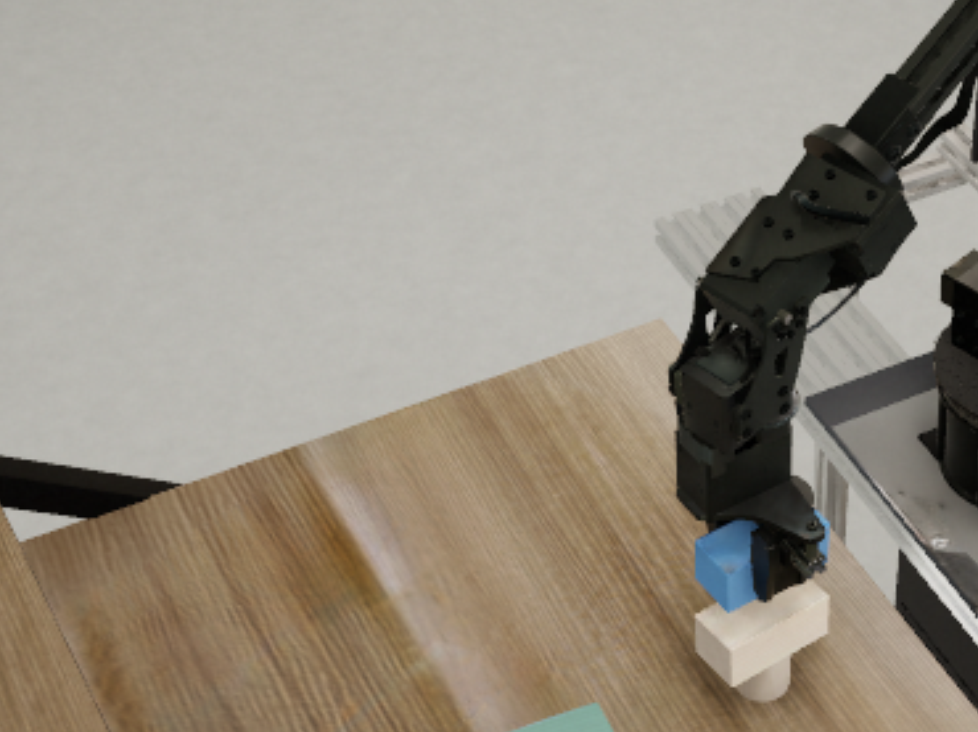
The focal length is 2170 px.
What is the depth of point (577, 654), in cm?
113.4
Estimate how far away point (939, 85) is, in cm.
97.1
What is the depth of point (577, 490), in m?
1.223
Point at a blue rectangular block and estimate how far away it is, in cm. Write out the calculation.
Position in the image: (717, 569)
Endpoints: (726, 525), (726, 609)
Apparent size = 609 - 525 = 84 px
Real size ~ 4.0 cm
Depth = focal length * real size / apparent size = 2170 * 4.0 / 84 = 103.3 cm
